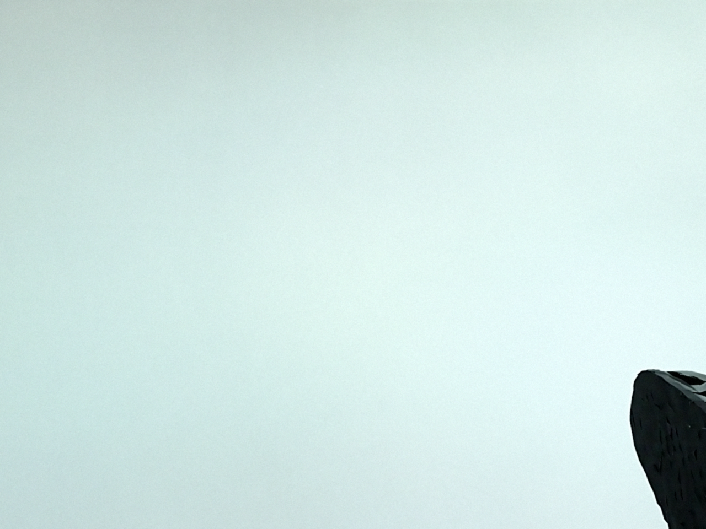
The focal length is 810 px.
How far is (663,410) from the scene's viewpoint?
0.319 ft

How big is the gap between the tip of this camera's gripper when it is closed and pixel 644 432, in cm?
5.3

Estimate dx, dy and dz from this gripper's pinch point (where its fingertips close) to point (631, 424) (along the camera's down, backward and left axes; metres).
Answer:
(0.011, 0.017, -0.047)

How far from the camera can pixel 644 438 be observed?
0.10 metres

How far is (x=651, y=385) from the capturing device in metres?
0.10

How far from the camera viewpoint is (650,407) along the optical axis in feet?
0.33

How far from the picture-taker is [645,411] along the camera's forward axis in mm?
102

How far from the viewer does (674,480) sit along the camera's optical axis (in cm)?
9.4

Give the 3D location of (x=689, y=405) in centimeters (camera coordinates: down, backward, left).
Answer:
(1.6, -9.0, -3.7)

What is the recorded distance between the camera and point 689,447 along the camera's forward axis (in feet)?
0.30

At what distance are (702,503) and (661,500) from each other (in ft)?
0.04

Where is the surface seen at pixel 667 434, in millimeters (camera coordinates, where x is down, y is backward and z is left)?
(20, -96, -37)

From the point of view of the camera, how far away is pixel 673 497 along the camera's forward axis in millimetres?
95

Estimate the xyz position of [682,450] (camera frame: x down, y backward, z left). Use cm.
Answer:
(2.1, -9.2, -3.7)

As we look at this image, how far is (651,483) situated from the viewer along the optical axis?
0.10 m
